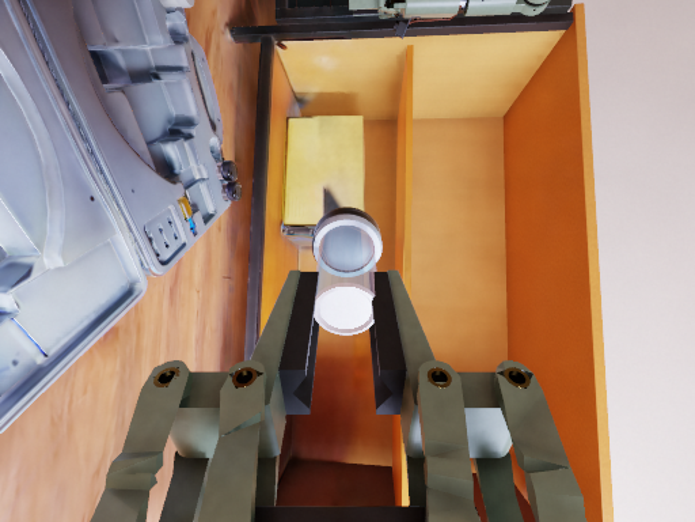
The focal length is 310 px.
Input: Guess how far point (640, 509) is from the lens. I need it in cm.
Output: Approximately 110.7 centimeters.
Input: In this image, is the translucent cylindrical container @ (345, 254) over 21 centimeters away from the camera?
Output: No.
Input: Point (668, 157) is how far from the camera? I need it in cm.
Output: Approximately 122.8 centimeters.
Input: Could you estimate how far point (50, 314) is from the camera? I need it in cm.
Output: Approximately 28.5 centimeters.
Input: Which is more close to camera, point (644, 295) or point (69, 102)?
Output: Point (69, 102).
